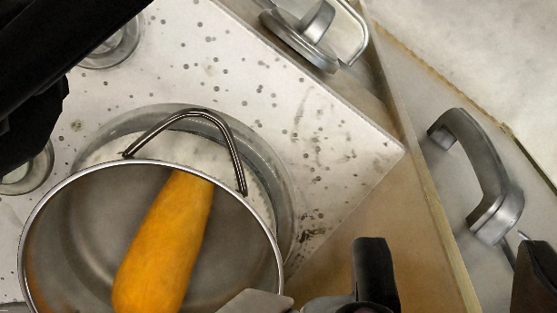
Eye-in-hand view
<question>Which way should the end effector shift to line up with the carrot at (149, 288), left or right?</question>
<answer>left</answer>
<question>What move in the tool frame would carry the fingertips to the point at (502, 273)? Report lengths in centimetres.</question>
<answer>6.3 cm right / 8.2 cm down / 17.0 cm forward</answer>
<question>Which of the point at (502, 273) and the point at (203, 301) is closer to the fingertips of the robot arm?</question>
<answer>the point at (502, 273)</answer>
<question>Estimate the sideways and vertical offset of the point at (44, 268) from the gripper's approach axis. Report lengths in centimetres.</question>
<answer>17.1 cm left / 8.4 cm down</answer>
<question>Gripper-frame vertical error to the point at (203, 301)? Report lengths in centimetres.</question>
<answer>12.6 cm down</answer>
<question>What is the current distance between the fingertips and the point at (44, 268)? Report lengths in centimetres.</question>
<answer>25.9 cm</answer>
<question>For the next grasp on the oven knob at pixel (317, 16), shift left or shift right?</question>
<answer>left</answer>
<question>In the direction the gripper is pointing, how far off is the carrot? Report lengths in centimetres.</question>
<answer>17.6 cm</answer>
